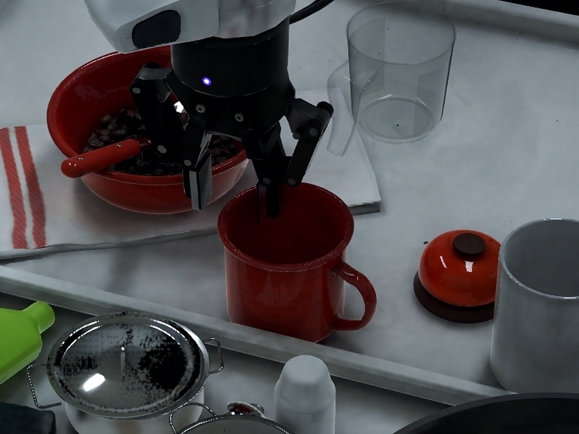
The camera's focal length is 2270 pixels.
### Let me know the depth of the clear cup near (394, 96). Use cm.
~166 cm

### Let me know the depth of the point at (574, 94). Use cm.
~175 cm

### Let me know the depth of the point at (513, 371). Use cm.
~148 cm

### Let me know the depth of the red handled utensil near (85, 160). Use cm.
~155 cm

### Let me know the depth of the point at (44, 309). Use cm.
~154 cm

